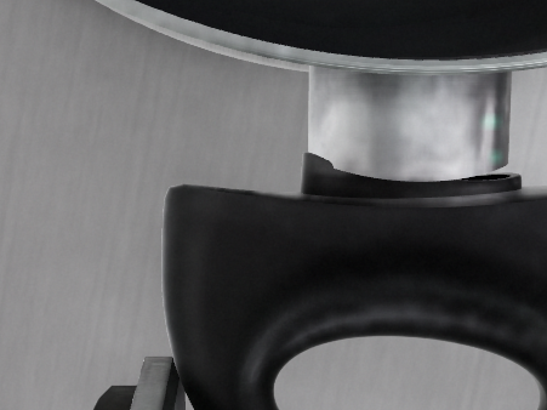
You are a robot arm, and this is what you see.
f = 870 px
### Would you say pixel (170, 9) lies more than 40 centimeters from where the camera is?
no

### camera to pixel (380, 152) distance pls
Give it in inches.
5.5 inches

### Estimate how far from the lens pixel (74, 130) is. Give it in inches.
9.2 inches

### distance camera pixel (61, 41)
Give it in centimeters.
23.0 centimeters

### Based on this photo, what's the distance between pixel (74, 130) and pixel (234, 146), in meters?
0.043 meters

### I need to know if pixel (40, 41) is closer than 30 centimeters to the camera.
yes

